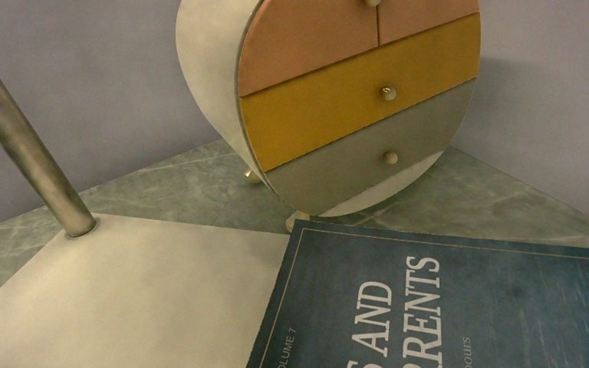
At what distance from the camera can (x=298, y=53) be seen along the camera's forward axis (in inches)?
9.58

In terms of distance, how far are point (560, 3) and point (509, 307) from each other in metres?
0.303

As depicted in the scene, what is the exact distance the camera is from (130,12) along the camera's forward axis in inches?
17.95

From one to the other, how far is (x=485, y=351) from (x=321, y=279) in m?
0.072

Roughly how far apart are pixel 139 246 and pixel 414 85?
0.272 m

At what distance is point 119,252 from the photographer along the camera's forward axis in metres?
0.291

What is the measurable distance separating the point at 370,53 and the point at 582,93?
20.0cm

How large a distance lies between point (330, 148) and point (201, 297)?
0.153 metres

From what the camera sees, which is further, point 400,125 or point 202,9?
point 400,125

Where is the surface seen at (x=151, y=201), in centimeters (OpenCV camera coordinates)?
(-18.4, 2.2, 45.5)

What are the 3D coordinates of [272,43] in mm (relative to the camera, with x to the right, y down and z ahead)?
(-14, -92, 231)

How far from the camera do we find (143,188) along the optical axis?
480 mm

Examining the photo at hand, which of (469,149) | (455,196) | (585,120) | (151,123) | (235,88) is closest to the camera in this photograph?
(235,88)

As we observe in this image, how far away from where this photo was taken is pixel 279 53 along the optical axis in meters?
0.236

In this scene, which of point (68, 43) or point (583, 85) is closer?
point (583, 85)

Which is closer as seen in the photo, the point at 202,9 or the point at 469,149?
the point at 202,9

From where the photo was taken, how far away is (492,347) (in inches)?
5.40

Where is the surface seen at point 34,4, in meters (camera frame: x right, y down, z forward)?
(-0.301, -0.208, 0.411)

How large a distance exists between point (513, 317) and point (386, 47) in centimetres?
21.2

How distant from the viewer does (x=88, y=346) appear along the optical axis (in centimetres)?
22.7

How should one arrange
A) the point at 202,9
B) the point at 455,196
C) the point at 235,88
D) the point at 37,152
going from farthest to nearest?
the point at 455,196 → the point at 202,9 → the point at 37,152 → the point at 235,88

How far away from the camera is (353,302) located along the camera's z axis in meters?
0.160

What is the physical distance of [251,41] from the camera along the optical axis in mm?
224
